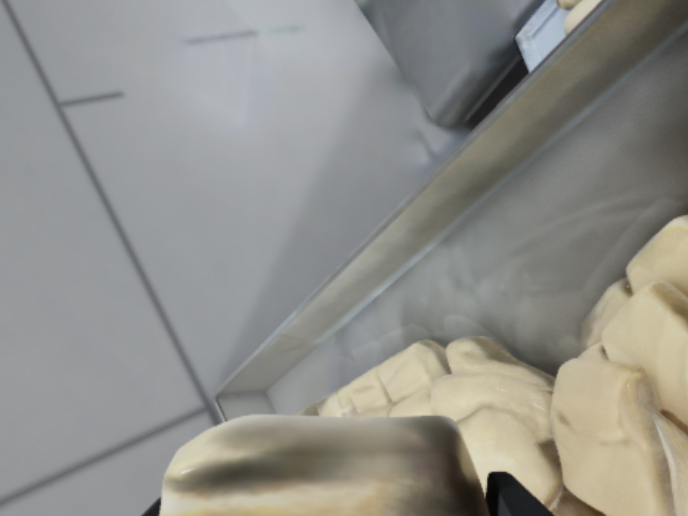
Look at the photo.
The nearer to the camera, of the spot at pixel (356,19) and the spot at pixel (262,129), is the spot at pixel (262,129).
The camera sees the spot at pixel (216,485) at a depth of 9.4 cm.
The spot at pixel (384,49) appears at a camera distance of 84.6 cm.
As the crow flies, the spot at pixel (2,454) to the spot at pixel (262,129) is 36.8 cm.
From the viewpoint of this photo, the spot at pixel (316,142) is 74.0 cm away.
Seen from the camera, the spot at pixel (659,162) lies at a depth of 26.0 cm.
From where the picture was taken, the spot at pixel (2,454) is about 49.7 cm away.
